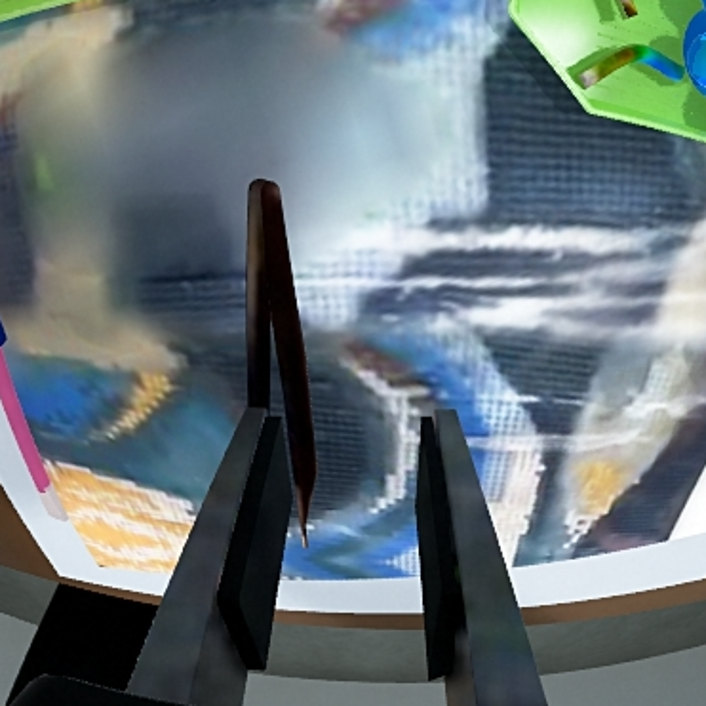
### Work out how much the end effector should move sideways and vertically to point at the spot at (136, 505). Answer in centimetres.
left by 8.3, then down by 6.4

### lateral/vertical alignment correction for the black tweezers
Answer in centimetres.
left by 2.0, then up by 1.8

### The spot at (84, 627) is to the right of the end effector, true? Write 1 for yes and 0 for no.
0

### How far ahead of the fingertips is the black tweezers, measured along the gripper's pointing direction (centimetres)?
3.4

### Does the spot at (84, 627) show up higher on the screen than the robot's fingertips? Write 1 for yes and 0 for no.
0

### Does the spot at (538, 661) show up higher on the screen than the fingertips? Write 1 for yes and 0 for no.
0

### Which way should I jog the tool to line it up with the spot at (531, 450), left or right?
right

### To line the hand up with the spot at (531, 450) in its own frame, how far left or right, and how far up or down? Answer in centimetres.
right by 5.3, then down by 3.3

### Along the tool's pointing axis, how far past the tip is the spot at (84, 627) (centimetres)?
7.0

